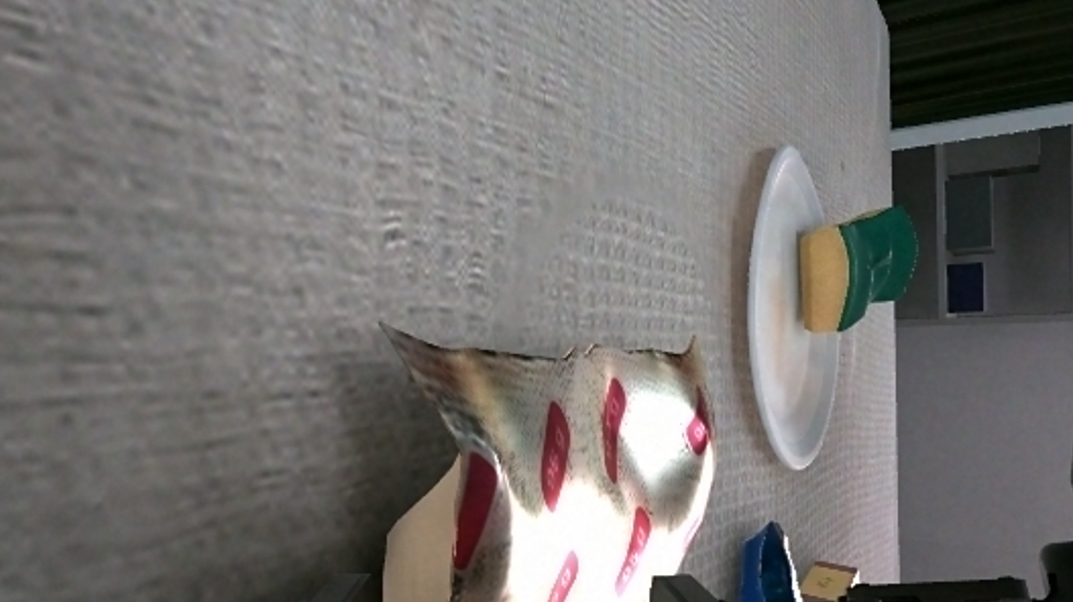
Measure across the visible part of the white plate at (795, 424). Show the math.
Physical span: about 17.4 cm
Opposite edges: (794, 148), (794, 469)
Span in the image = 469 - 148 = 321 px
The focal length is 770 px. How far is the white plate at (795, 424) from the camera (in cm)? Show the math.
Depth = focal length * physical span / span in the image = 770 * 17.4 / 321 = 41.7 cm
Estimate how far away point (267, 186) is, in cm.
14.6
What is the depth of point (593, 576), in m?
0.173
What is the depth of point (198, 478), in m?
0.133
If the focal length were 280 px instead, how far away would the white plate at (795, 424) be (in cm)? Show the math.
Depth = focal length * physical span / span in the image = 280 * 17.4 / 321 = 15.2 cm
